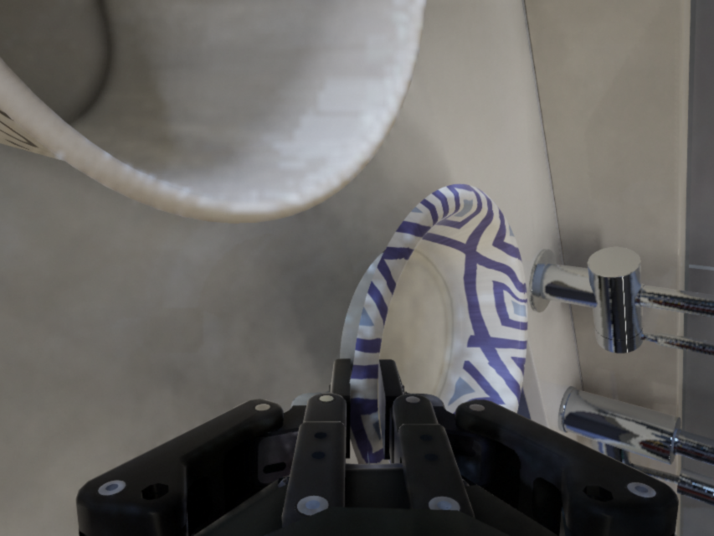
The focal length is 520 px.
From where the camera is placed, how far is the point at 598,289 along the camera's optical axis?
0.431 meters

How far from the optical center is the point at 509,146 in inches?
15.56

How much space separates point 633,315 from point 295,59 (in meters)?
0.410

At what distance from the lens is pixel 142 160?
11.1 cm

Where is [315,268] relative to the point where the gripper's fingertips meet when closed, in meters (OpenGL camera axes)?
(-0.024, 0.045, -0.049)

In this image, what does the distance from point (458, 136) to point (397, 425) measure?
0.780 ft

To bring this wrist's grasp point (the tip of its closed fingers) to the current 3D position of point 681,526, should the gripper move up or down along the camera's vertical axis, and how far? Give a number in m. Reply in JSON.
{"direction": "down", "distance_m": 0.327}

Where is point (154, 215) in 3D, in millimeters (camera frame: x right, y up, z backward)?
(-72, 19, -186)

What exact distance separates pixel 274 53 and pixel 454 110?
22.7cm

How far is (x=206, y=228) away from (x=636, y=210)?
1.236ft

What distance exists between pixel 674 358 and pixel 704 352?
0.104 metres

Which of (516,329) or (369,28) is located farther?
(516,329)

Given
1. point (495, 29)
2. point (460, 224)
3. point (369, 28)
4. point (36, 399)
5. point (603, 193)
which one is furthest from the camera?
point (603, 193)

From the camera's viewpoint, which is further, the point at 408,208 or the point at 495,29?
the point at 495,29

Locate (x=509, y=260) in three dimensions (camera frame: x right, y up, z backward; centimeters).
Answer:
(7.8, 0.4, -27.0)

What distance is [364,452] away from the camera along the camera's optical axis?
0.590 feet

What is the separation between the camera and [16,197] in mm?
152

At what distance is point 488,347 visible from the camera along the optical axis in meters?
0.289

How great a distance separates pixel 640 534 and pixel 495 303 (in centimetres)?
18.2

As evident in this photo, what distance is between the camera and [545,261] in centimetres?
47.4

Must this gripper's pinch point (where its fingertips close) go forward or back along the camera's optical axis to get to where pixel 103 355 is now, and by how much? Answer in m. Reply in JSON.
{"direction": "back", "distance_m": 0.025}

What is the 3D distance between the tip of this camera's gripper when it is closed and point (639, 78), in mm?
312

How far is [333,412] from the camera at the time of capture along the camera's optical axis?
0.486ft

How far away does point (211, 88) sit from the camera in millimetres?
131

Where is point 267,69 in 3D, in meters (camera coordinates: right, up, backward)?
(-0.021, 0.046, -0.122)

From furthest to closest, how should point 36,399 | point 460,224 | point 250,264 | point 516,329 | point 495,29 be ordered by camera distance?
point 495,29 > point 516,329 > point 460,224 > point 250,264 > point 36,399
